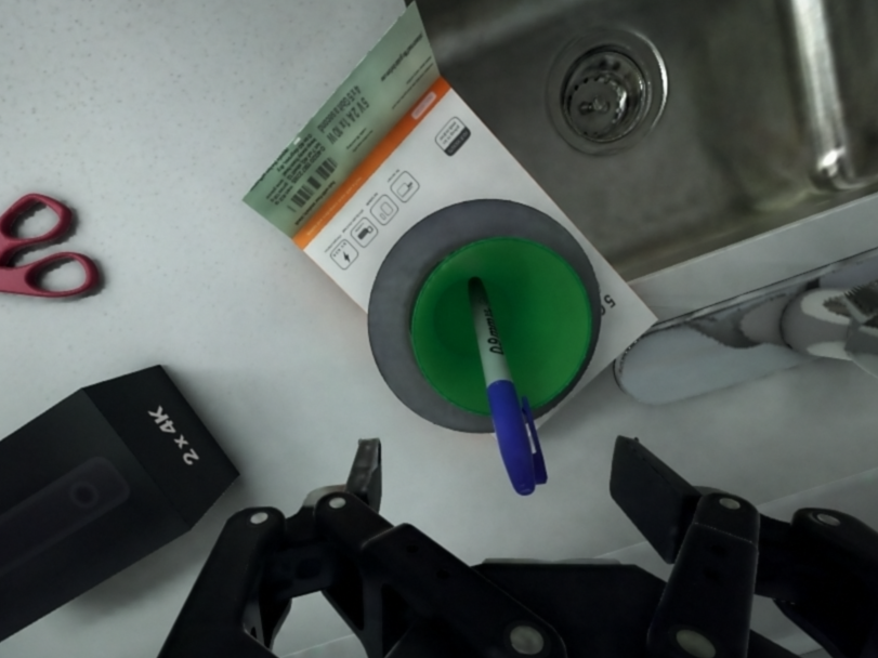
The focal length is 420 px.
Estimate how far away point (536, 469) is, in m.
0.156
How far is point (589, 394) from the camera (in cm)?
31.1
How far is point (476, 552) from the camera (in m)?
0.336
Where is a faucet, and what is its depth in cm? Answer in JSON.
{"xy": [817, 320], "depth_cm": 25.6}
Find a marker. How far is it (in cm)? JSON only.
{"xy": [490, 367], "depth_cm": 19.1}
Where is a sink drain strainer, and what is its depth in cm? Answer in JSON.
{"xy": [594, 105], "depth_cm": 42.5}
